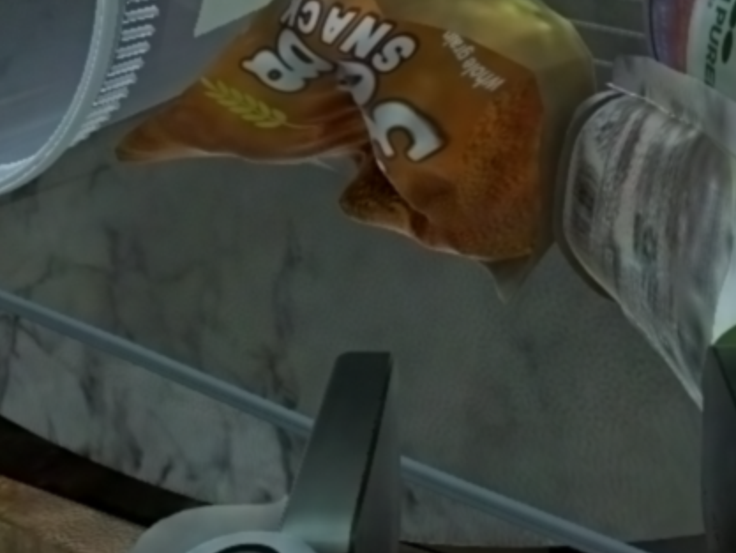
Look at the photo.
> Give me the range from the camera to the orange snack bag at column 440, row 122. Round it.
10in, roughly.
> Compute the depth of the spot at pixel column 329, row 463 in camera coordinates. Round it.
About 4in.
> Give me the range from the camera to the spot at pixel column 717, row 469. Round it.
Maybe 5in.
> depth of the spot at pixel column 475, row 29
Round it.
The spot at pixel column 475, row 29 sits about 10in away.
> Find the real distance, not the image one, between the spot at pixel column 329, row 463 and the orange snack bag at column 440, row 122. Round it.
Approximately 7in.
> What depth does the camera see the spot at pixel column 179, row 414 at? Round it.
It's about 18in away.
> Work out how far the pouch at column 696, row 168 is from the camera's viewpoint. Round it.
Maybe 8in.
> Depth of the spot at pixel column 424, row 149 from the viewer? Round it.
10in.
